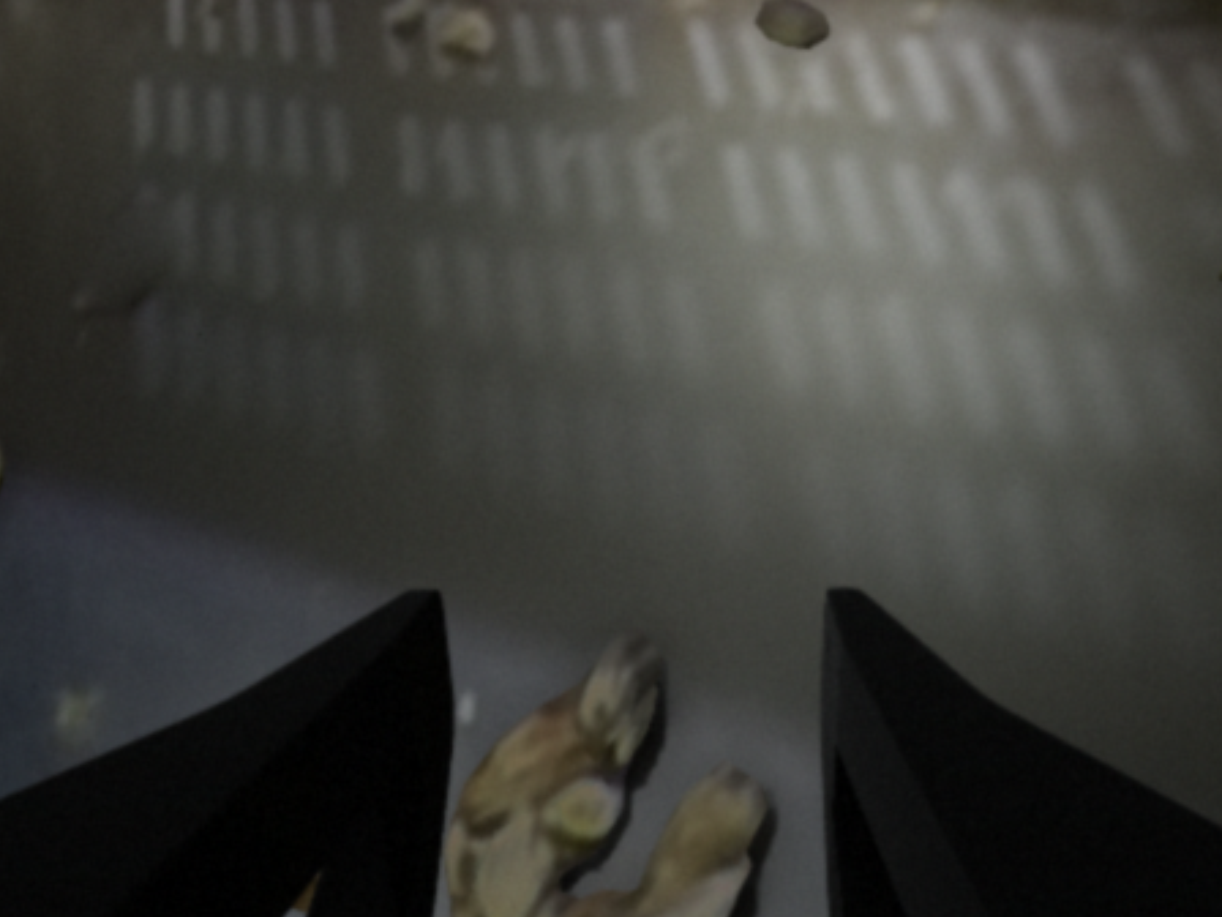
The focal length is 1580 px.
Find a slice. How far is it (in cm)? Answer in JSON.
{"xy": [617, 680], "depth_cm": 27.9}
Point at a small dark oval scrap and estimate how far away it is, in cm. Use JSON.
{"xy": [795, 28], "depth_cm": 31.4}
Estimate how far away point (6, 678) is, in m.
0.340
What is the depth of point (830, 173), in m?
0.304
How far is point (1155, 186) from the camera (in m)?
0.279
